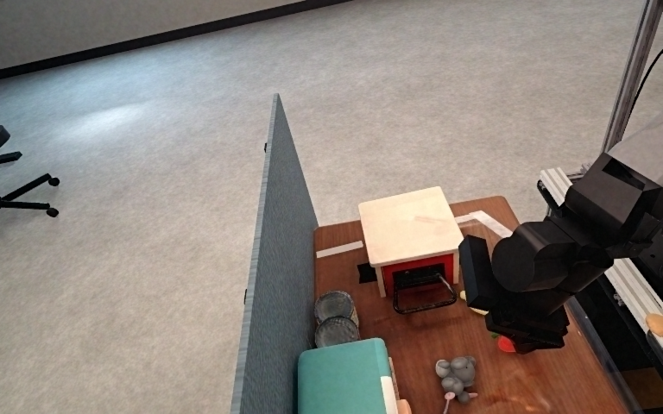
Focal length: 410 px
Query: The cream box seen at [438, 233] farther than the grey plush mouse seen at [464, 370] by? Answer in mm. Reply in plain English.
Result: My estimate is 101 mm.
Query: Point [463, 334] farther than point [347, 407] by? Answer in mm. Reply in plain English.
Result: My estimate is 197 mm.
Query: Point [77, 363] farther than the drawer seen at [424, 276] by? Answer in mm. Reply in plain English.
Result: My estimate is 885 mm.
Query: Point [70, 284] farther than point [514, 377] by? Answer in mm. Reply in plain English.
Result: My estimate is 1316 mm.
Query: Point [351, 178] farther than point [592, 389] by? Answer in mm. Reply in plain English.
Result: My estimate is 1527 mm.
